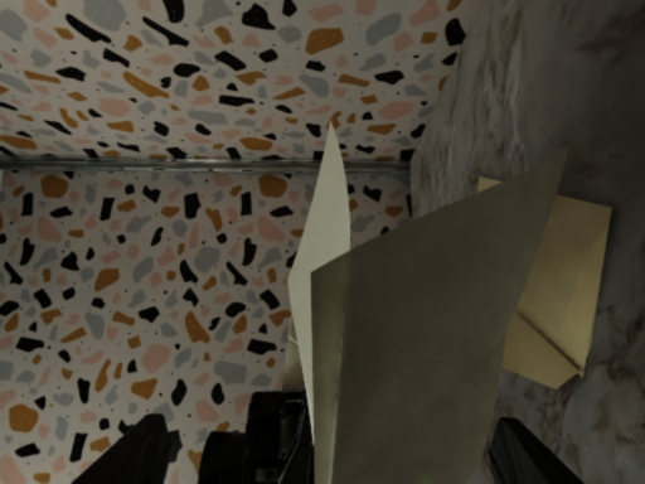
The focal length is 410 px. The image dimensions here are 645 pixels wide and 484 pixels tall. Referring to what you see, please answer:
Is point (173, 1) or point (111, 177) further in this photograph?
point (111, 177)

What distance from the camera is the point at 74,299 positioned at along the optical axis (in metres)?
0.89

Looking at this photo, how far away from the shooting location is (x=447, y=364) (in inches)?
6.10

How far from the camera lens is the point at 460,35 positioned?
0.55 m

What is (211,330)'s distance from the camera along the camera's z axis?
2.839 feet

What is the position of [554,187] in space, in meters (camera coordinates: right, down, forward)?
(0.088, -0.021, 0.154)

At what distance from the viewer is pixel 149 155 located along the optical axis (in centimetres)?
90.3

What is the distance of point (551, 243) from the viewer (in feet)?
0.98

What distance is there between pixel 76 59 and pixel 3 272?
56.0cm

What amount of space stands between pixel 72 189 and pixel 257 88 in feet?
1.81

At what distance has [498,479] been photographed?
9.4 centimetres

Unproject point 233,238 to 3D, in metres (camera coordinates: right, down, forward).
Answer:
(-0.197, -0.007, 0.904)

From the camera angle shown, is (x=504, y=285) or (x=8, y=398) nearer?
(x=504, y=285)

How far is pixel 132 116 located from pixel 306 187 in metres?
0.37

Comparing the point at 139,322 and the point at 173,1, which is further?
the point at 139,322

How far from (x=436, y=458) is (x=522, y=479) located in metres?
0.12

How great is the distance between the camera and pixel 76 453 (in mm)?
818
